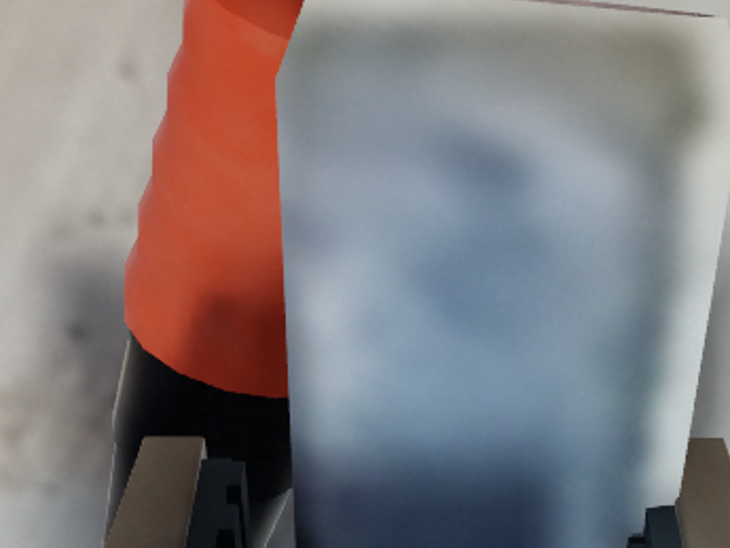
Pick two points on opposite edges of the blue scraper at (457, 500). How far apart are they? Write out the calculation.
True span ≈ 2.6 cm
Endpoints: (294, 500), (674, 500)
Span in pixels = 674 - 294 = 380 px
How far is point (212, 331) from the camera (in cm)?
14.3
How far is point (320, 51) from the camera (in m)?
0.09
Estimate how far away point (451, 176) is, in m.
0.09
